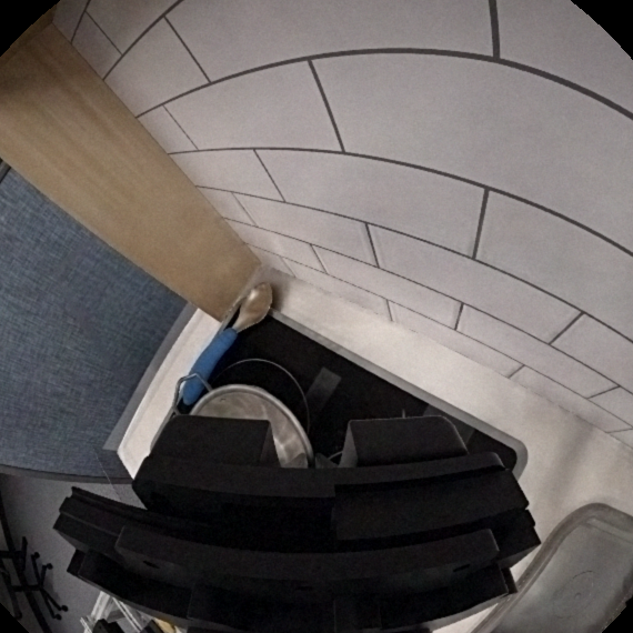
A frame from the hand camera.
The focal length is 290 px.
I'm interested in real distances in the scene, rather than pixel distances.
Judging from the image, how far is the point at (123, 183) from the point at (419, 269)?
18.8 centimeters
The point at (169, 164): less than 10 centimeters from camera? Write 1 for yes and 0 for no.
0
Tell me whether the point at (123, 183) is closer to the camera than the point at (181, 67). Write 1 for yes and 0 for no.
0
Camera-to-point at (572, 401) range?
12.7 centimeters
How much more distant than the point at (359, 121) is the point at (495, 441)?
7.8 centimeters
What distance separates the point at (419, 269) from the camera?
13.0 centimeters
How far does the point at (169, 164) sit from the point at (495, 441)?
29.1 centimeters
